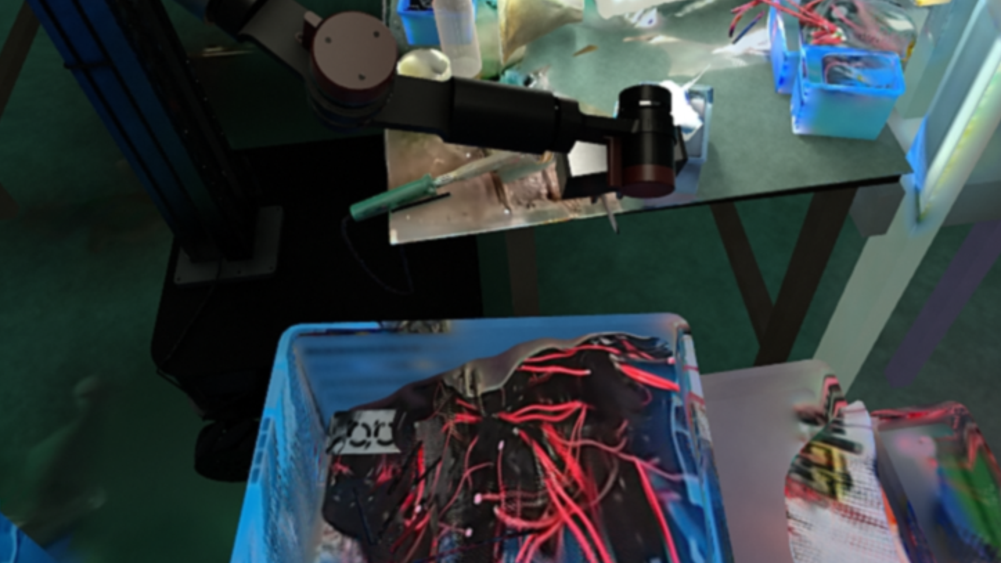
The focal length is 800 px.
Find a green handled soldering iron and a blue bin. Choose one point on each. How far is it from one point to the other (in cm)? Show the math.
Green handled soldering iron: pixel (396, 198), depth ~ 105.2 cm
Blue bin: pixel (821, 87), depth ~ 105.6 cm
Gap across the image ~ 58.0 cm
Depth gap = 105.6 - 105.2 = 0.4 cm
Straight-line distance = sqrt(gap across the image**2 + depth gap**2) = sqrt(58.0**2 + 0.4**2) = 58.0 cm
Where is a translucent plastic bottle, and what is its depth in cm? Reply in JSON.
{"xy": [464, 31], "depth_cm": 116.1}
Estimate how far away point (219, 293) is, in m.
1.497
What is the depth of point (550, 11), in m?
1.184
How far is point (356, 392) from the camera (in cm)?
128.2
